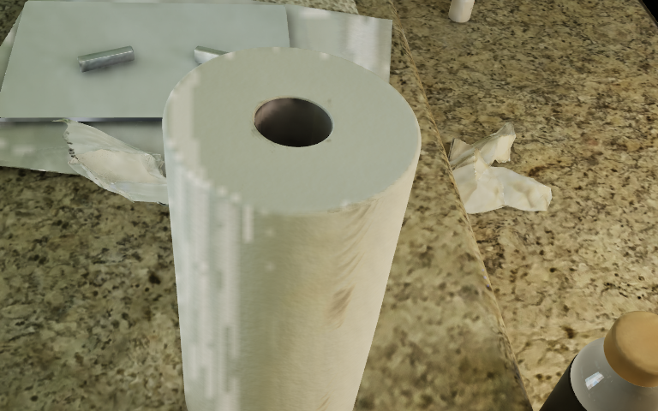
distance the white paper towel roll at [316, 158] and the crumpled white paper towel at [101, 151]
Answer in inches.
13.9 inches

What's the camera's distance to the crumpled tissue at [477, 158], in inches?
37.2 inches

What is the depth value of the crumpled white paper towel at [101, 151], in inches?
26.7 inches

If I'm looking through this camera, how far away is the white paper towel roll at [316, 158], in inches?
15.1 inches

Checking: how far is the spot at pixel [523, 26] from my camera right now, in inches?
46.6 inches

The spot at pixel [468, 163] is how far from the camera, in inches?
37.0 inches

Is the spot at pixel [37, 184] at less than 59 inches from the camera?
yes

